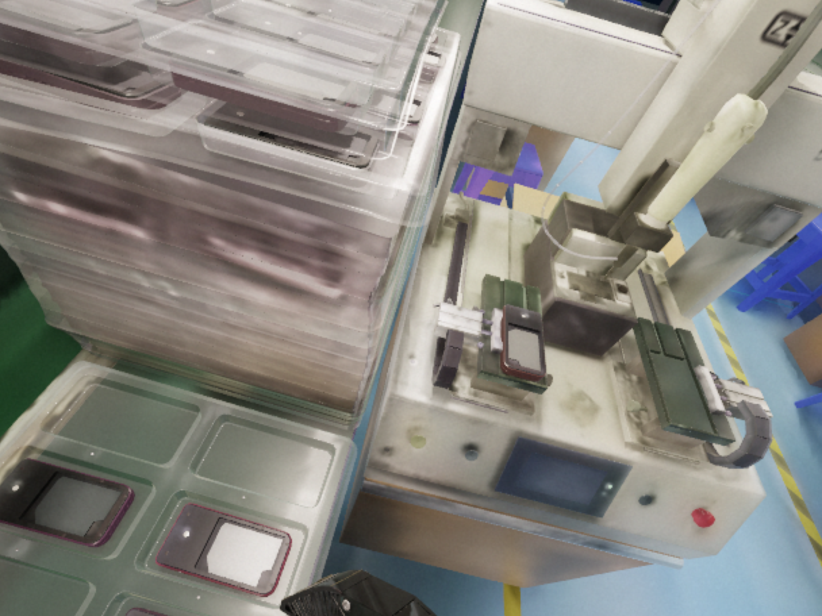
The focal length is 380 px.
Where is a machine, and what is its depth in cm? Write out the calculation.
Pixel: (700, 401)
Edges: (639, 445), (705, 367)
Span in pixels = √((705 − 639)² + (445 − 367)²) = 102 px
True span ≈ 14.2 cm
Depth = focal length × true span ÷ span in pixels = 380 × 14.2 ÷ 102 = 52.9 cm
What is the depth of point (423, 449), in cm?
52.1
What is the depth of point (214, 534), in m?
0.355
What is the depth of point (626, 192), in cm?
47.6
